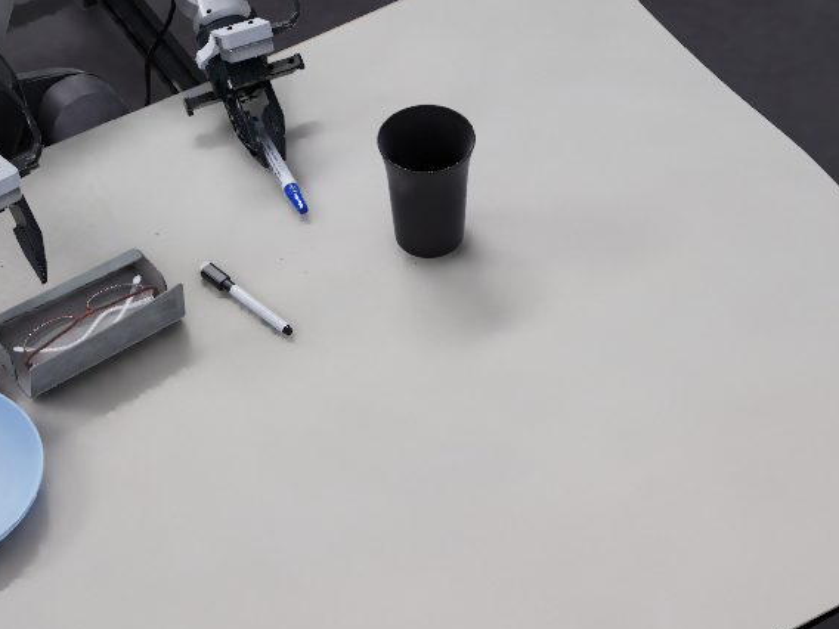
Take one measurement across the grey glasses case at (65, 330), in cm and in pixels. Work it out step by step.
Actual size ~ 16.1 cm
Edge pixels: (0, 363), (165, 281)
Size in the image = sqrt((165 - 0)**2 + (363 - 281)**2) = 184 px
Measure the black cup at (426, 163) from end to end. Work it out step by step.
Actual size ~ 13.6 cm
Edge pixels: (426, 104), (426, 258)
Size in the image = 258 - 104 = 154 px
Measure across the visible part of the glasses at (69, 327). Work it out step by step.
Actual size ~ 12.0 cm
Edge pixels: (25, 352), (145, 285)
Size in the image = sqrt((145 - 25)**2 + (352 - 285)**2) = 137 px
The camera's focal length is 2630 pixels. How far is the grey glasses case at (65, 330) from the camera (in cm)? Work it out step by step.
Depth = focal length * actual size / size in the image = 2630 * 16.1 / 184 = 230.1 cm
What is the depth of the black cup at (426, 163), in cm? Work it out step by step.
Depth = focal length * actual size / size in the image = 2630 * 13.6 / 154 = 232.3 cm
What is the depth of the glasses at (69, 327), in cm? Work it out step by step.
Depth = focal length * actual size / size in the image = 2630 * 12.0 / 137 = 230.4 cm
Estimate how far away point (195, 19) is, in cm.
242.1
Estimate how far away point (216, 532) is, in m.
2.133
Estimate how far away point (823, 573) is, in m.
2.097
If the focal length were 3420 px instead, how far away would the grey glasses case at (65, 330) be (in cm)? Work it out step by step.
Depth = focal length * actual size / size in the image = 3420 * 16.1 / 184 = 299.3 cm
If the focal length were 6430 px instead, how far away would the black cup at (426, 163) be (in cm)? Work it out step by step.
Depth = focal length * actual size / size in the image = 6430 * 13.6 / 154 = 567.8 cm
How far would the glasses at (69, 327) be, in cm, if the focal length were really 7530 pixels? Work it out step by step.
Depth = focal length * actual size / size in the image = 7530 * 12.0 / 137 = 659.6 cm
